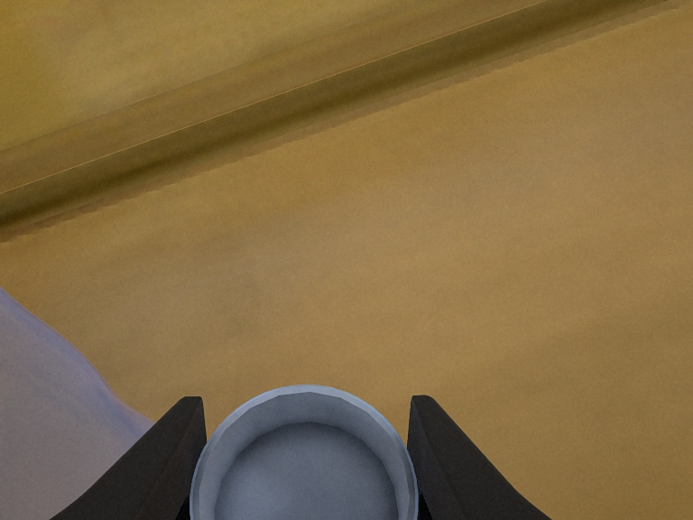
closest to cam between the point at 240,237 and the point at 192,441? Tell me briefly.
That would be the point at 192,441.
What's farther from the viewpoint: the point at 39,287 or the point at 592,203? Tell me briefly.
I think the point at 39,287.
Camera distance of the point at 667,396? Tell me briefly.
About 0.248 metres from the camera.
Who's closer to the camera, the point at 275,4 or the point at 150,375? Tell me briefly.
That would be the point at 150,375.
